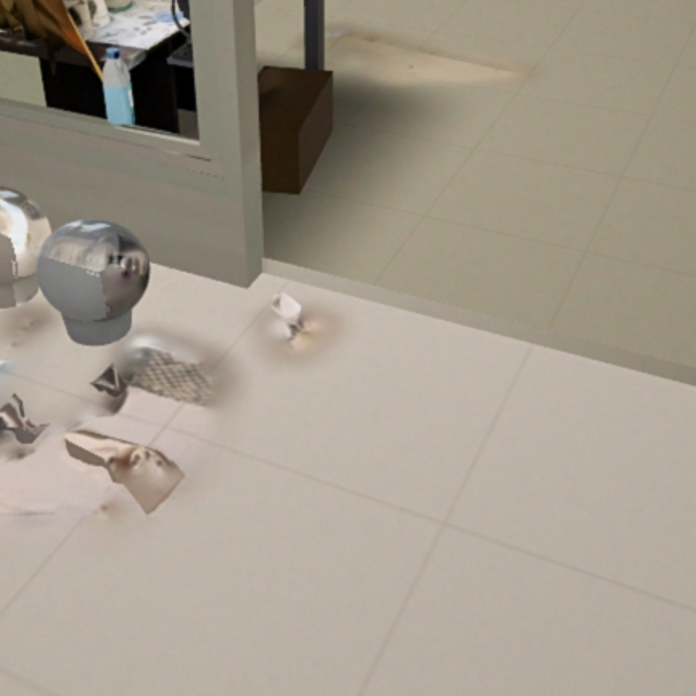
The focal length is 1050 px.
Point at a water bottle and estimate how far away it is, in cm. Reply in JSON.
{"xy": [124, 111], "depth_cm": 247.9}
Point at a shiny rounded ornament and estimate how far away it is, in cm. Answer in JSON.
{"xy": [0, 257], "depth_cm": 237.2}
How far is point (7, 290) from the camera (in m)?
2.469
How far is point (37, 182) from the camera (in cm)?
269.1
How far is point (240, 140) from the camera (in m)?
2.312
